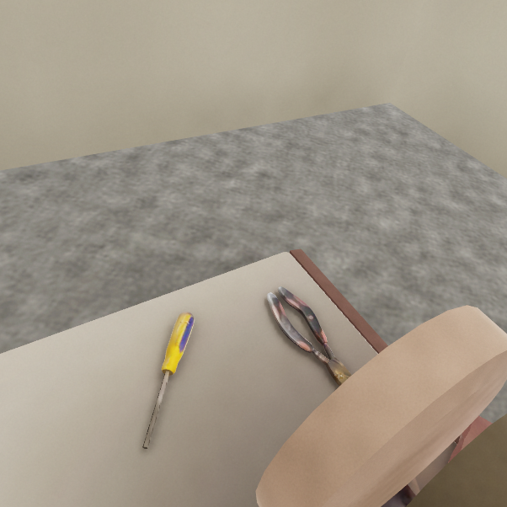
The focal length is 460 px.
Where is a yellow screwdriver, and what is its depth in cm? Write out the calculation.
Pixel: (177, 347)
Edge pixels: (143, 448), (188, 311)
Size in pixels = √((188 − 143)² + (448 − 311)²) = 144 px
Real size ≈ 13.5 cm
Depth = focal length × real size ÷ size in pixels = 460 × 13.5 ÷ 144 = 43.1 cm
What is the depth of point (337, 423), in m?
0.18
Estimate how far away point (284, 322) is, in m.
0.51
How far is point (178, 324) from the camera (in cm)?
47.8
